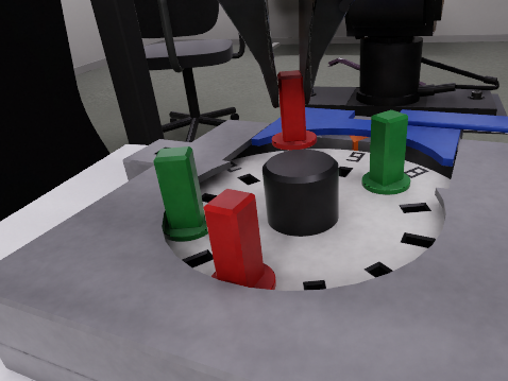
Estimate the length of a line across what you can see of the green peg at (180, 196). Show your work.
True size ≈ 4.1 cm
Endpoints: (173, 147), (187, 240)
Apparent size = √((187 − 173)² + (240 − 147)²) = 94 px
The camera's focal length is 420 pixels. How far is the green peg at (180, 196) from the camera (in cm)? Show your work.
Distance from the camera = focal length × true size / apparent size = 420 × 4.1 / 94 = 18.3 cm
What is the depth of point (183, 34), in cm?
187.4
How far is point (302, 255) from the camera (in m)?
0.176
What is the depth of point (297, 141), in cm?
23.2
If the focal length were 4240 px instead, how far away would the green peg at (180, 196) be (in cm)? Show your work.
Distance from the camera = focal length × true size / apparent size = 4240 × 4.1 / 94 = 184.9 cm
